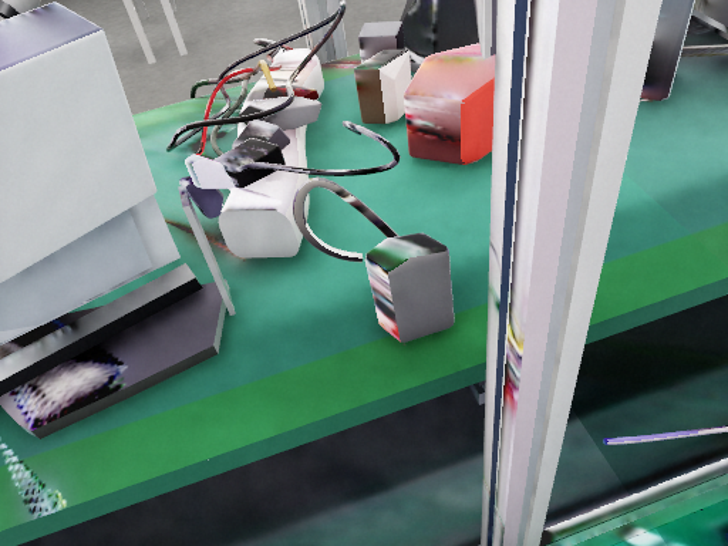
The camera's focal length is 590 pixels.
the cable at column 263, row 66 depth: 520 millimetres
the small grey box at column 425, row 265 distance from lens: 351 millimetres
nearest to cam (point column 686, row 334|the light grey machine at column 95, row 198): the light grey machine at column 95, row 198
